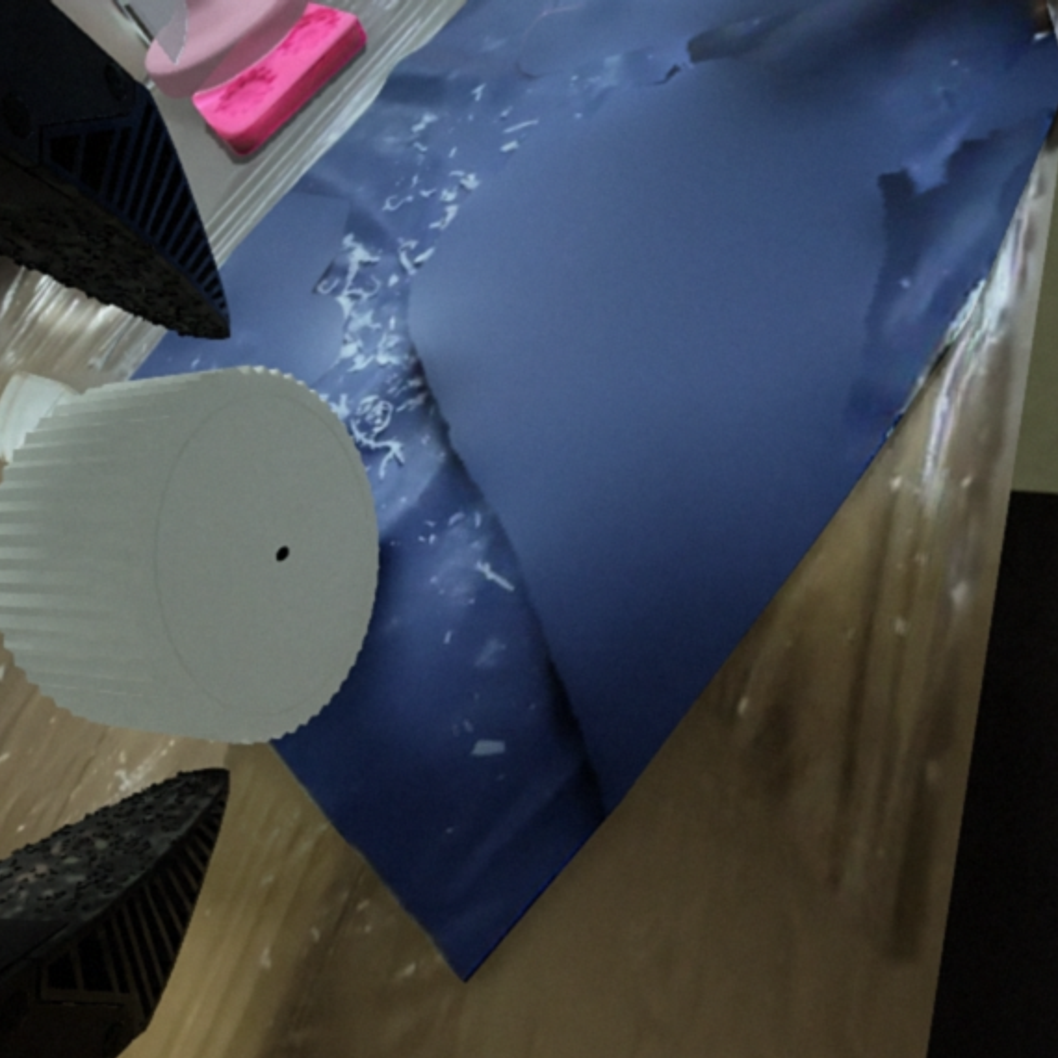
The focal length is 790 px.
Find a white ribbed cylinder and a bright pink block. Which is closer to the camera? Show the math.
White ribbed cylinder: pixel (210, 589), depth ≈ 16.6 cm
Bright pink block: pixel (297, 77), depth ≈ 35.6 cm
Compare the depths: 16.6 < 35.6
Closer: white ribbed cylinder
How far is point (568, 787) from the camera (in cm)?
18.6
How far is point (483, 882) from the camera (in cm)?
18.2
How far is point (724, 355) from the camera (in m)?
0.225
